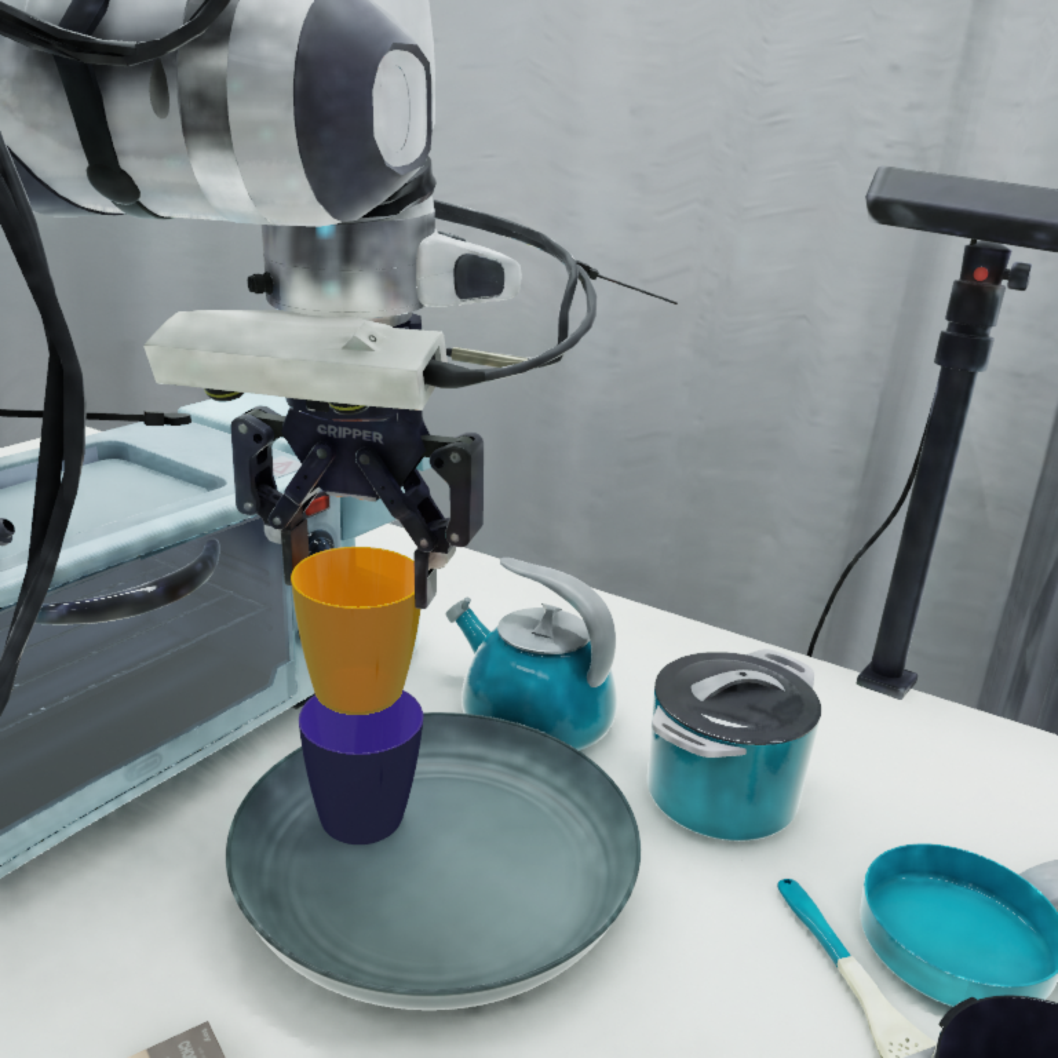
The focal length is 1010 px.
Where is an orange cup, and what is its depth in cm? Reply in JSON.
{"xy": [342, 616], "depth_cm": 56.4}
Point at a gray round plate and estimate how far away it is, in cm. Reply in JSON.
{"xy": [404, 920], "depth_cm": 59.1}
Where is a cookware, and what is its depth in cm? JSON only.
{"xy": [758, 699], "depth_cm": 67.4}
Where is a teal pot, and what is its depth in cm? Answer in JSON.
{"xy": [699, 788], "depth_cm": 66.5}
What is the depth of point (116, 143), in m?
0.39
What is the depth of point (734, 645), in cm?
92.5
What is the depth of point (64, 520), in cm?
29.8
